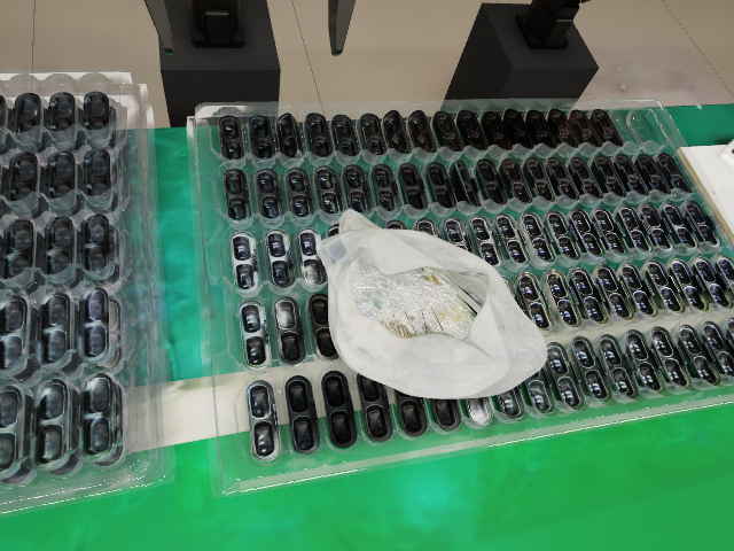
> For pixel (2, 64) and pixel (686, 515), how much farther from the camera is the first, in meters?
Subtracting the depth of pixel (686, 515) from that of pixel (2, 64) gives 1.076 metres.
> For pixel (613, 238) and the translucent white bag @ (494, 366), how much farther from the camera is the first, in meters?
Subtracting the depth of the translucent white bag @ (494, 366) from that of pixel (613, 238) gives 0.181 metres.
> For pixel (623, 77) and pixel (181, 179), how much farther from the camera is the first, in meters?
Subtracting the depth of pixel (181, 179) from that of pixel (623, 77) gives 1.489 metres.
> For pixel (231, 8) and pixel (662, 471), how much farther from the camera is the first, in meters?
Subtracting the depth of pixel (662, 471) from that of pixel (231, 8) gives 0.127 metres.
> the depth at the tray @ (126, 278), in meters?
The camera depth at the tray @ (126, 278) is 0.450 metres.
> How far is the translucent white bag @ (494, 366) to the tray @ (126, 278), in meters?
Between the translucent white bag @ (494, 366) and the tray @ (126, 278), the distance is 0.307 metres.
